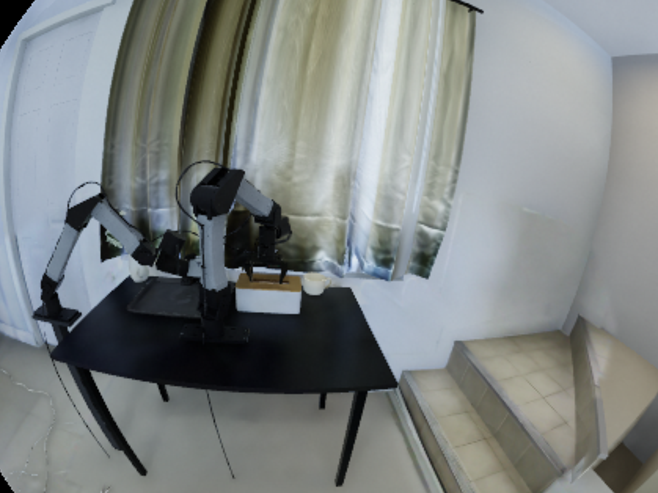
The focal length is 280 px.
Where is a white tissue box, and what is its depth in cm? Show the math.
Pixel: (275, 299)
Edge pixels: (235, 299), (299, 303)
Apparent span = √((299 - 235)² + (303 - 299)²) = 64 px
True span ≈ 21.6 cm
Depth = focal length × true span / apparent span = 280 × 21.6 / 64 = 94.5 cm
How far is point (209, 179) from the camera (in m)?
0.60
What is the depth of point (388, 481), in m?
0.98
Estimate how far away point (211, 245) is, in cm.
61.7
